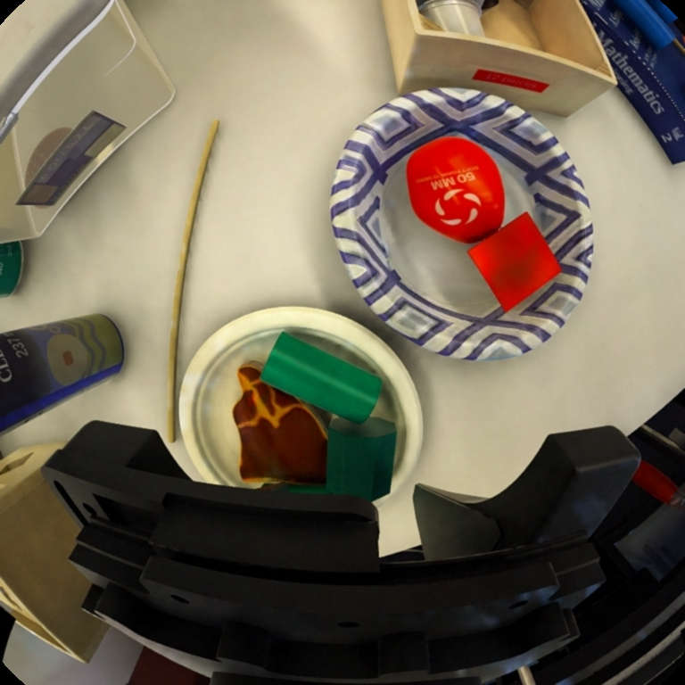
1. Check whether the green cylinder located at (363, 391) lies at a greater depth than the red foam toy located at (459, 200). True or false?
True.
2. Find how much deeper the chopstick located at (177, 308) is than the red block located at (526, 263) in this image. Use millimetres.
41
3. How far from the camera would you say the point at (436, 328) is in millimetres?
153
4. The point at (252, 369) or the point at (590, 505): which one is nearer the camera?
point at (590, 505)
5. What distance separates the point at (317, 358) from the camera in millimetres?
162
